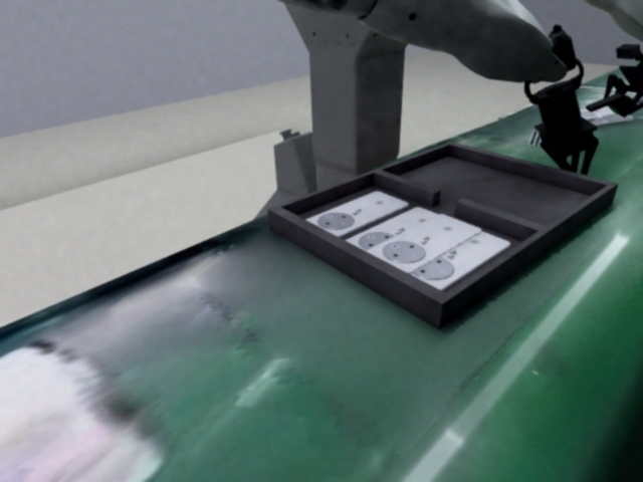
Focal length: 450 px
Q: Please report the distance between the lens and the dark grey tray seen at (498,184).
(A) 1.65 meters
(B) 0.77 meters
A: B
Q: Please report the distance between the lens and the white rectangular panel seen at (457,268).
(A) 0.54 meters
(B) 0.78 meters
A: A
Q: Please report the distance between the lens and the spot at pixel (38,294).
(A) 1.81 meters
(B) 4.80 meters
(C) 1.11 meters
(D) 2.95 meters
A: A
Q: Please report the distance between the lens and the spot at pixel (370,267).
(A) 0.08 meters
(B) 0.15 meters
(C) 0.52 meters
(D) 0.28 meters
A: C
